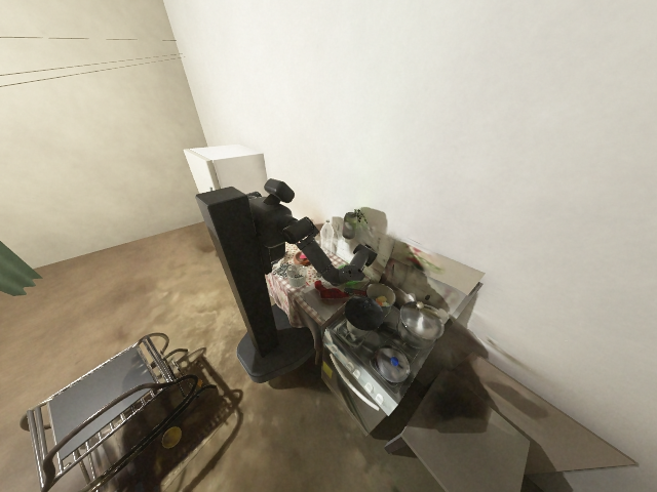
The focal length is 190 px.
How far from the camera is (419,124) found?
34.40 inches

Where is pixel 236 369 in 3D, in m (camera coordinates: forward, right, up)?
(1.664, -0.805, -1.084)

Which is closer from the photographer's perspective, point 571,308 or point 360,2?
point 571,308

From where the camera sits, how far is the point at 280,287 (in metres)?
1.48

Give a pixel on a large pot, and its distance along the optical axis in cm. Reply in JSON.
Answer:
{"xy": [401, 329], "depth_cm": 106.1}

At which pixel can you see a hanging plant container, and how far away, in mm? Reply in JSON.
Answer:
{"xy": [351, 232], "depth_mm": 1365}

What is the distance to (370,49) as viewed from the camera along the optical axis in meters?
0.89

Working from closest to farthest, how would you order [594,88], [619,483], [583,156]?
[594,88]
[583,156]
[619,483]

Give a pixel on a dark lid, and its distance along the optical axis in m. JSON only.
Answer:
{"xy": [373, 318], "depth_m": 0.985}

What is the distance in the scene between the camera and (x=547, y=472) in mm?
1101

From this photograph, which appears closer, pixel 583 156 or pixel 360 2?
pixel 583 156

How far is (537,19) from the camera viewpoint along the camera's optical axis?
0.56 m

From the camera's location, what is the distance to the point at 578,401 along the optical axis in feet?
2.87

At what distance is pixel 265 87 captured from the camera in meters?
1.51

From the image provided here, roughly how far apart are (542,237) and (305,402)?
1804 mm

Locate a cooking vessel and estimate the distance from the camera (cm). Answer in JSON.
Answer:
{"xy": [373, 291], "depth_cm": 128.9}

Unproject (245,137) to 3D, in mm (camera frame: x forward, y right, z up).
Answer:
(2058, -896, 1174)

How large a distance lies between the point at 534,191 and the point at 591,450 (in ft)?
4.21

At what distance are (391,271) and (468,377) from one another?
0.84 meters

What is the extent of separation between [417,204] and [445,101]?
1.456ft

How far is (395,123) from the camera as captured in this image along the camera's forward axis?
3.092ft
